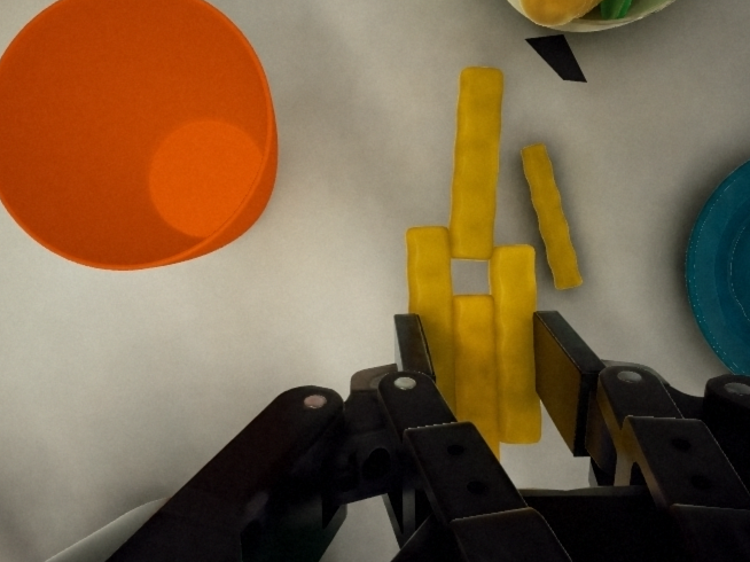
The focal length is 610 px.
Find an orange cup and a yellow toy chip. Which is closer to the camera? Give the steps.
Orange cup: at (94, 140), depth ≈ 20.7 cm
Yellow toy chip: at (518, 294), depth ≈ 16.6 cm
Comparison: 16.6 < 20.7
Closer to the camera: yellow toy chip
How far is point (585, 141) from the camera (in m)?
0.235
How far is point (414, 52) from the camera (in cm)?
23.9
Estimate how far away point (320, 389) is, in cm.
12.2
